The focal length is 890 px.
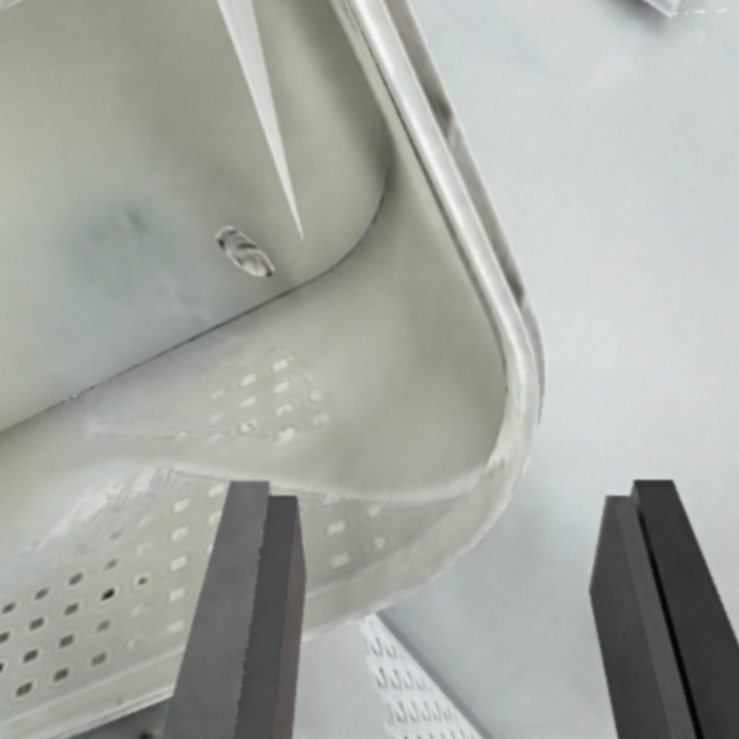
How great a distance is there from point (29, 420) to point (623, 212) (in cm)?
18.2

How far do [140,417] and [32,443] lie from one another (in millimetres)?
38

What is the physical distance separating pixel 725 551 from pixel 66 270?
259mm

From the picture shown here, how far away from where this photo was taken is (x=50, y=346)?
0.250 metres

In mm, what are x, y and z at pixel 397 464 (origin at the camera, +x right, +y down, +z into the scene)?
(6, 20, 188)

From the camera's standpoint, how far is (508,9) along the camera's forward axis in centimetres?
21.4

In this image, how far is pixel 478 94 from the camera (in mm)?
224

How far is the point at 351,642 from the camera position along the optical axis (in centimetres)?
29.4

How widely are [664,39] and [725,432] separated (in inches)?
5.46

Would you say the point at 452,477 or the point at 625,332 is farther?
the point at 625,332

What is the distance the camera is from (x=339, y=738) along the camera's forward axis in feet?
0.808

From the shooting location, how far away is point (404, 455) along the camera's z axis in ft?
0.615

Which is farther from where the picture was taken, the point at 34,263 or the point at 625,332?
the point at 625,332

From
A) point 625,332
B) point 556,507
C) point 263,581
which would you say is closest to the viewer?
point 263,581

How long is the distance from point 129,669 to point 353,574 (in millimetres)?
53

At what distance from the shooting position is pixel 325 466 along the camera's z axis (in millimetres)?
200

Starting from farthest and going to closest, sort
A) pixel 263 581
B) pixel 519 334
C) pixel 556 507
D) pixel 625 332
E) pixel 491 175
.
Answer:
pixel 556 507 > pixel 625 332 > pixel 491 175 > pixel 519 334 > pixel 263 581

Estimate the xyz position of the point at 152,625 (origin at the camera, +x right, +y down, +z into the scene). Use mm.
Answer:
(-47, 56, 191)

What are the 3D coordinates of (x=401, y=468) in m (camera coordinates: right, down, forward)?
(0.007, 0.021, 0.186)

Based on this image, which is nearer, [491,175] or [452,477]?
[452,477]

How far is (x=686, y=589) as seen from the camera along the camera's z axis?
0.081 metres

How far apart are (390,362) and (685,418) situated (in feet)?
0.441

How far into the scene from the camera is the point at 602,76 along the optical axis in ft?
0.739
